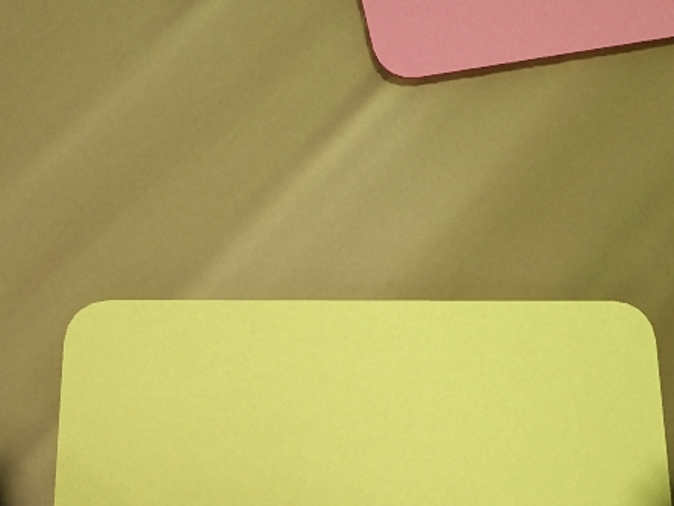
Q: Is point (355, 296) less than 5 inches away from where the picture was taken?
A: Yep.
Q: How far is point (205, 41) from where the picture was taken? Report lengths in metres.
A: The depth is 0.09 metres.
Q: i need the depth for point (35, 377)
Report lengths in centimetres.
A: Around 8 centimetres.
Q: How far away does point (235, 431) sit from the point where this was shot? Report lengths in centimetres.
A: About 8 centimetres.
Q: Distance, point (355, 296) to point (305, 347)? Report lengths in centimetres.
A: Approximately 1 centimetre.
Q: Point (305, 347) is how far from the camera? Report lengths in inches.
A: 3 inches from the camera.
